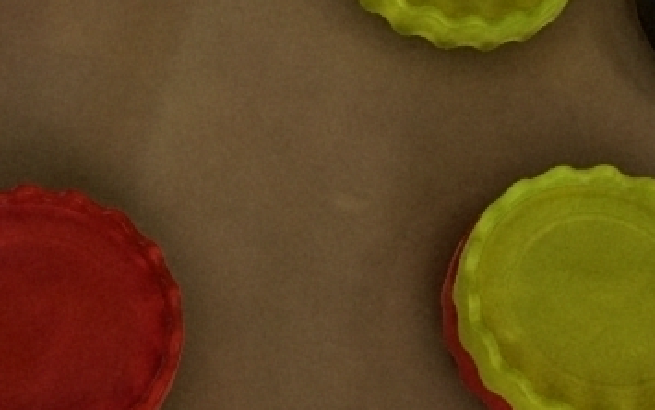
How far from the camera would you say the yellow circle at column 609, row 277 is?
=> Around 7.7 inches.
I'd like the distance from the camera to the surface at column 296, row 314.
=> Around 7.8 inches.
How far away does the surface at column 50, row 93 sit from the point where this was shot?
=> Around 8.1 inches.
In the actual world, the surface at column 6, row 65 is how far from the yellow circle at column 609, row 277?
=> Around 2.8 inches.
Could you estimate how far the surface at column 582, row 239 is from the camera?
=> Around 7.8 inches.
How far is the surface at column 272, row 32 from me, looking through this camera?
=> Around 8.5 inches.
